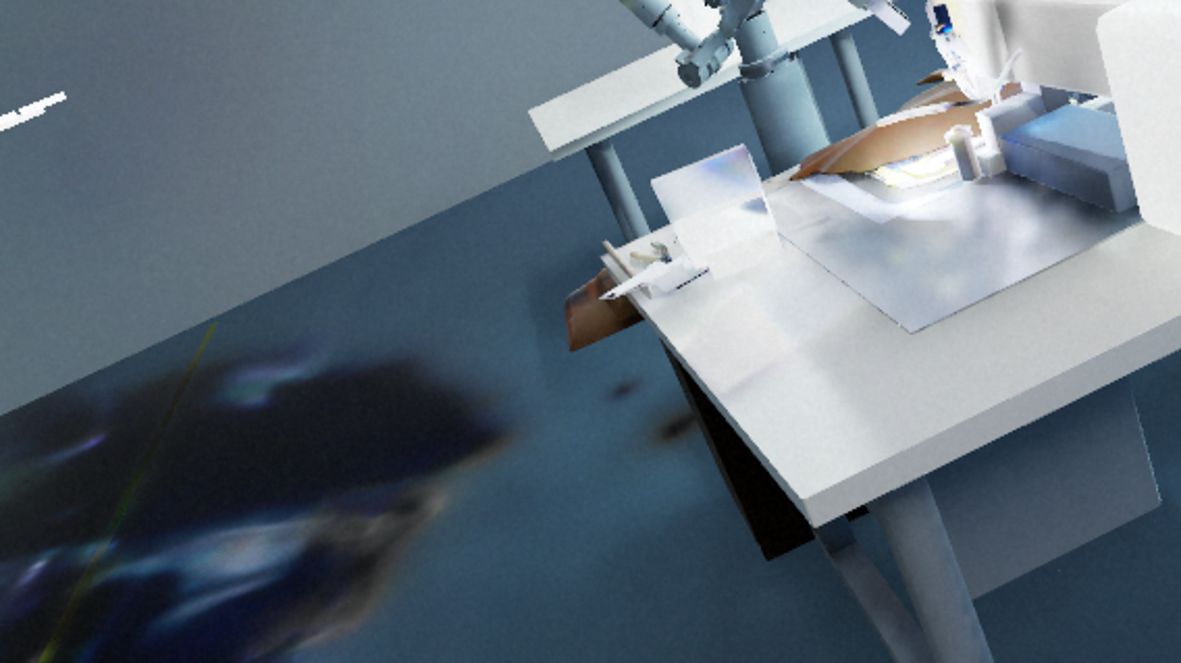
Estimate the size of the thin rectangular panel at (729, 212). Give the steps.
True span ≈ 16.1 cm
Endpoints: (675, 234), (765, 198)
Apparent span = √((765 - 675)² + (234 - 198)²) = 97 px
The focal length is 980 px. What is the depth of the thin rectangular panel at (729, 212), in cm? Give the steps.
Depth = focal length × true span / apparent span = 980 × 16.1 / 97 = 162.7 cm
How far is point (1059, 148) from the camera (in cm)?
144.3
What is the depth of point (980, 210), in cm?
152.3
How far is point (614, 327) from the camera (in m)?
2.044
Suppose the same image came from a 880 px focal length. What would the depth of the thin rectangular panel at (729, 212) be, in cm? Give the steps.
Depth = focal length × true span / apparent span = 880 × 16.1 / 97 = 146.1 cm
